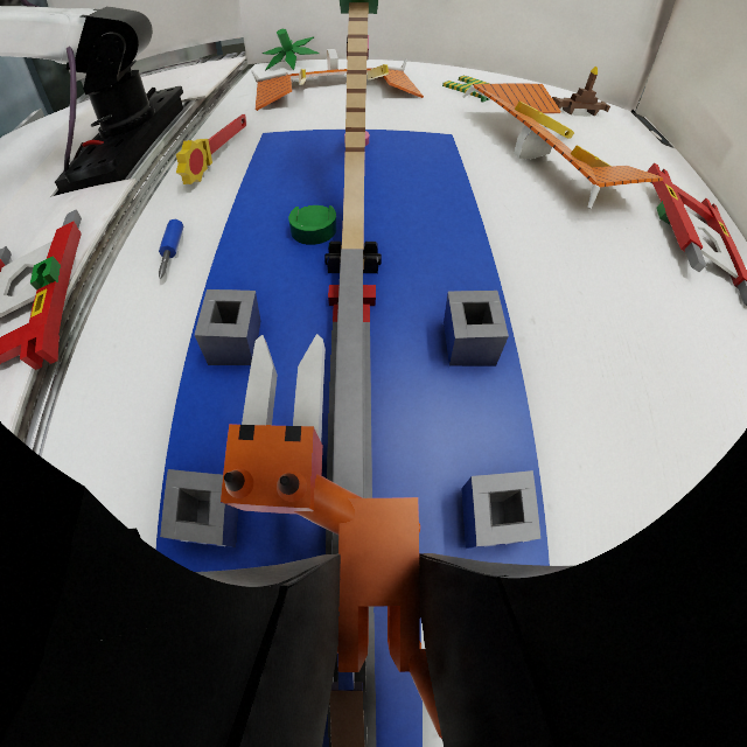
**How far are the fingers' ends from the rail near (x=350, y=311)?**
118 mm

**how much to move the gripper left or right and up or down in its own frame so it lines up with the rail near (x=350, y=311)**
12 mm to the left, 38 mm up

